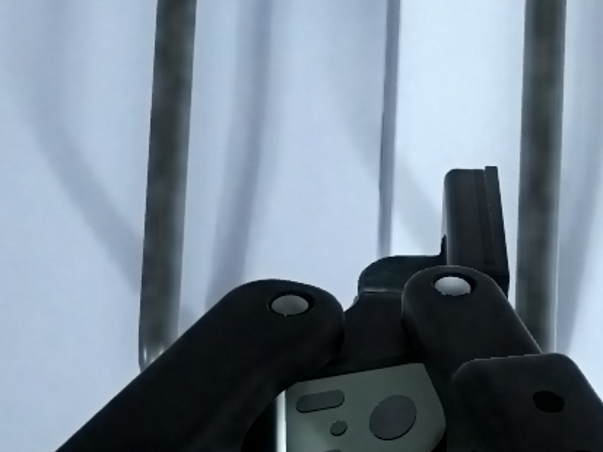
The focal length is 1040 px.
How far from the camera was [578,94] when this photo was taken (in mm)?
222

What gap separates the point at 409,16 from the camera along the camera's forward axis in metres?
0.23

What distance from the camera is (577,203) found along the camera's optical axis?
0.22 meters

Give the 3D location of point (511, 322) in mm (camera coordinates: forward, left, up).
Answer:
(113, -23, -11)

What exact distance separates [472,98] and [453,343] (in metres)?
0.13

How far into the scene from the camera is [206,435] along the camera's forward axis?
0.10m

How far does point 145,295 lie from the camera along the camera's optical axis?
0.697 ft

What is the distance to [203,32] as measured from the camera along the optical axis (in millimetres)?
247

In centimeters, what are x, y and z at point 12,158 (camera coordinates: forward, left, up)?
(25.9, 6.8, 1.6)

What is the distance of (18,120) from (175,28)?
0.06 metres

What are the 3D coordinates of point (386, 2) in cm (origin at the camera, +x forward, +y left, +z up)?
(23.6, -1.9, 5.1)

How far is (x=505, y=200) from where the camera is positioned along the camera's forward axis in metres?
0.23

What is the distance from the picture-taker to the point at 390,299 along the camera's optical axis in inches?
5.13

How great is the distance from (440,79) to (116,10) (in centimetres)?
8.0

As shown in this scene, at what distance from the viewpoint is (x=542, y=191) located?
0.19 metres
